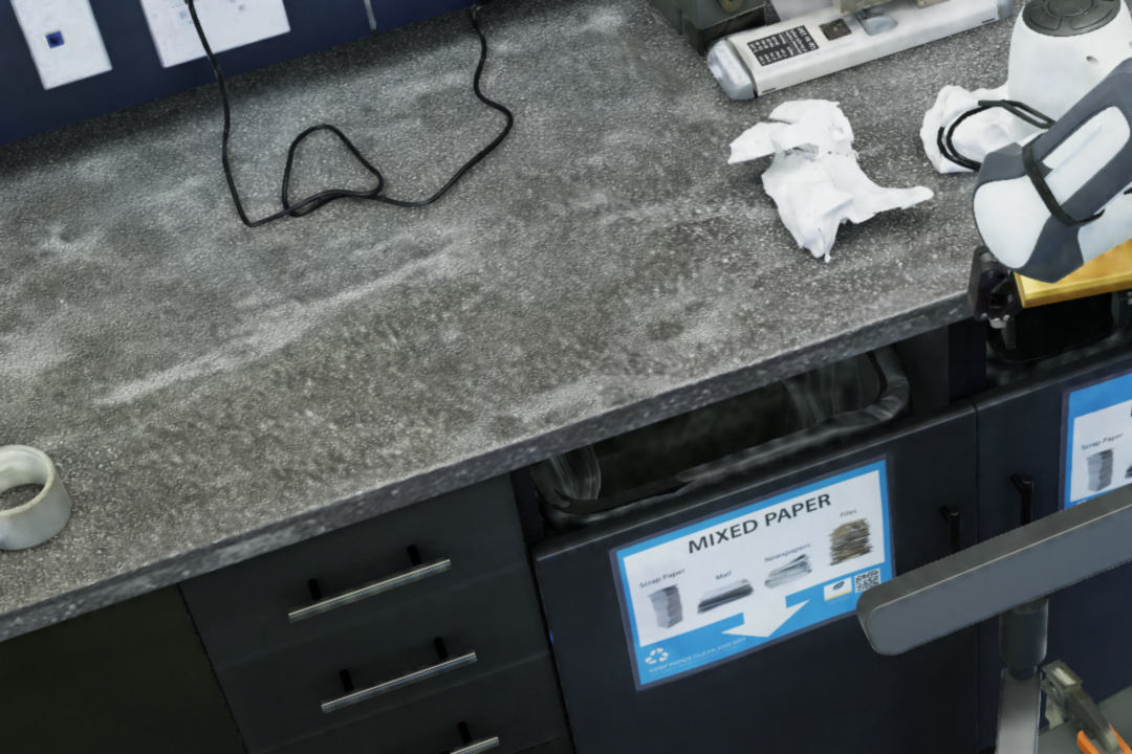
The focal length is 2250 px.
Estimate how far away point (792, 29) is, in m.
2.305
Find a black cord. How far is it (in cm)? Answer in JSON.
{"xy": [312, 207], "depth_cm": 221.7}
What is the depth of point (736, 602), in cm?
226.4
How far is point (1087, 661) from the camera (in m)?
2.570
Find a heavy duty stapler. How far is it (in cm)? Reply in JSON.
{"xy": [805, 48], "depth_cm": 228.2}
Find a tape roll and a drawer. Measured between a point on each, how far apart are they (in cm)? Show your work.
Tape roll: at (55, 497), depth ≈ 194.2 cm
Drawer: at (325, 671), depth ≈ 212.7 cm
Offset across the image ≈ 26.9 cm
Depth offset = 212.7 − 194.2 = 18.5 cm
Straight-line distance = √(offset across the image² + depth offset²) = √(26.9² + 18.5²) = 32.6 cm
